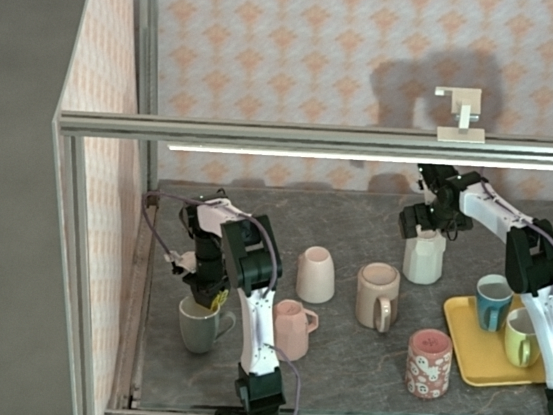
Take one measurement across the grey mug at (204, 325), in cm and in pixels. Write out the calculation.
True size ≈ 11.3 cm
Endpoints: (181, 301), (218, 339)
Size in the image = √((218 - 181)² + (339 - 301)²) = 53 px
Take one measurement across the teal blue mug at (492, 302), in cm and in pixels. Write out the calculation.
True size ≈ 7.7 cm
Endpoints: (475, 302), (512, 302)
Size in the image = 512 - 475 = 37 px
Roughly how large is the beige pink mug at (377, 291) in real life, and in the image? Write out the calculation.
True size ≈ 13.8 cm
Endpoints: (375, 327), (380, 262)
Size in the image = √((380 - 375)² + (327 - 262)²) = 65 px
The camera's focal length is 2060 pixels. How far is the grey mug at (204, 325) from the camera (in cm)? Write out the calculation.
Depth = focal length · true size / size in the image = 2060 · 11.3 / 53 = 439.2 cm
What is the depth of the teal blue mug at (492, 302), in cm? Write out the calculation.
Depth = focal length · true size / size in the image = 2060 · 7.7 / 37 = 428.7 cm
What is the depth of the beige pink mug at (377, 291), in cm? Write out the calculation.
Depth = focal length · true size / size in the image = 2060 · 13.8 / 65 = 437.4 cm
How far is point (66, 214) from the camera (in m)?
3.44
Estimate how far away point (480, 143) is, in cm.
325.7
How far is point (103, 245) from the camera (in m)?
3.90
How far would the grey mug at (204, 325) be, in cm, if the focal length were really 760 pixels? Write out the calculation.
Depth = focal length · true size / size in the image = 760 · 11.3 / 53 = 162.0 cm
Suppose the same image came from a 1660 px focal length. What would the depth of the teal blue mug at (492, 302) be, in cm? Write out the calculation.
Depth = focal length · true size / size in the image = 1660 · 7.7 / 37 = 345.5 cm
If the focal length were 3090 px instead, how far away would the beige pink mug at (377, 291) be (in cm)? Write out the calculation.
Depth = focal length · true size / size in the image = 3090 · 13.8 / 65 = 656.0 cm
